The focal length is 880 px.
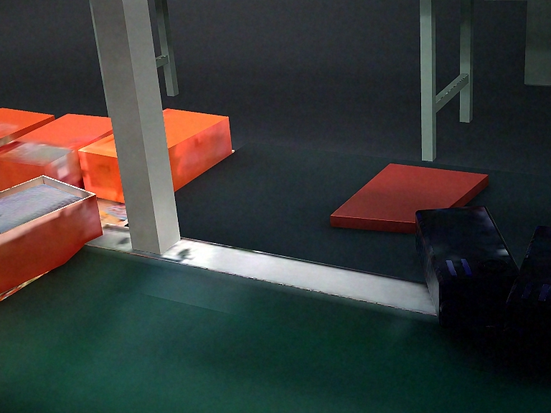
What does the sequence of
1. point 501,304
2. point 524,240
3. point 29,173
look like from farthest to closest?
point 29,173 > point 524,240 > point 501,304

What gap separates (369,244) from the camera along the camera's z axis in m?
0.928

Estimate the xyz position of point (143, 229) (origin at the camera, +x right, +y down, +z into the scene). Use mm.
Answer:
(-141, 25, 936)

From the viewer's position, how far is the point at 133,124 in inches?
34.80

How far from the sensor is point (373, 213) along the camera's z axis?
0.964 metres

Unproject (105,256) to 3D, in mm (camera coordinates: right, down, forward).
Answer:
(-187, 55, 959)

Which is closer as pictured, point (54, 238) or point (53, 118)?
point (54, 238)

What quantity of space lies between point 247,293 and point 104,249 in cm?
19.4

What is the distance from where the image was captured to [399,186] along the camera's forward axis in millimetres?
1025

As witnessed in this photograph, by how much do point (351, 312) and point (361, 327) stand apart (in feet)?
0.066

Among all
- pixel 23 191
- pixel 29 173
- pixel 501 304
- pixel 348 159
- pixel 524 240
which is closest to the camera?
pixel 501 304

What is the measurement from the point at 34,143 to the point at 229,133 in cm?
25.9

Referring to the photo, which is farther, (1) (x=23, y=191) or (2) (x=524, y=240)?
(1) (x=23, y=191)

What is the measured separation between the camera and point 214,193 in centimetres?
108.9

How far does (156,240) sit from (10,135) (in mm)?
377

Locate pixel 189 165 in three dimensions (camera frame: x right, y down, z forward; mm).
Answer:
(-112, -53, 1143)

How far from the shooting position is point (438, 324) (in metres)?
0.780

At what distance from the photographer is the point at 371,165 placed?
1131 mm

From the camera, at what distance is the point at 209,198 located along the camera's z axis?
1076mm

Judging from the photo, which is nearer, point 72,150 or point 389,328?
point 389,328

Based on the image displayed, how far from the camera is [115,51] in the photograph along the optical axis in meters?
0.857

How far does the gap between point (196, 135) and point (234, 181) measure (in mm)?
83

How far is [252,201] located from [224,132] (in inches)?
6.89
